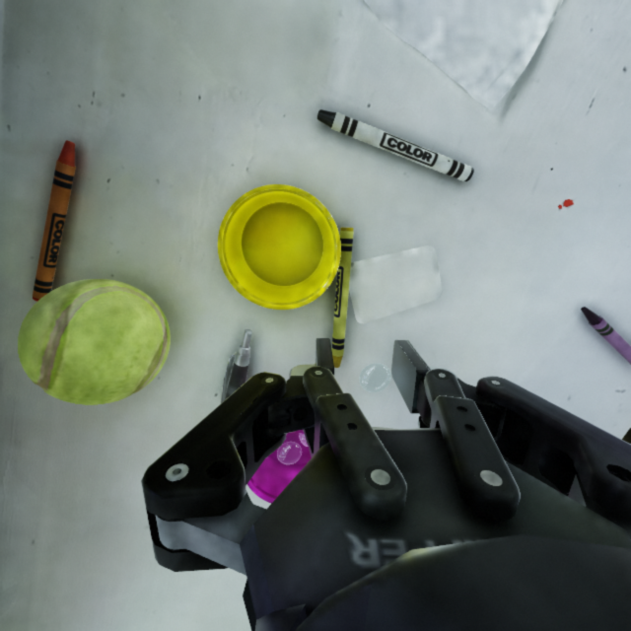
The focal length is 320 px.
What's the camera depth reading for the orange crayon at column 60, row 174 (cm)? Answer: 15.9
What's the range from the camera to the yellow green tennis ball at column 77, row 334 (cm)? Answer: 13.2
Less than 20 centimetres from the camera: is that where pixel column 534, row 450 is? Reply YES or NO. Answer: YES
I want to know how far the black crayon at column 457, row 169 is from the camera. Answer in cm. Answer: 16.9
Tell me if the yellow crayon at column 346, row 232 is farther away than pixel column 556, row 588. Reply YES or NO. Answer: YES
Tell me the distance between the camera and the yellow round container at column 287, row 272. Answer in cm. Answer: 18.4
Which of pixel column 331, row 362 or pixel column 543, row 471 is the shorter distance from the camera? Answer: pixel column 543, row 471
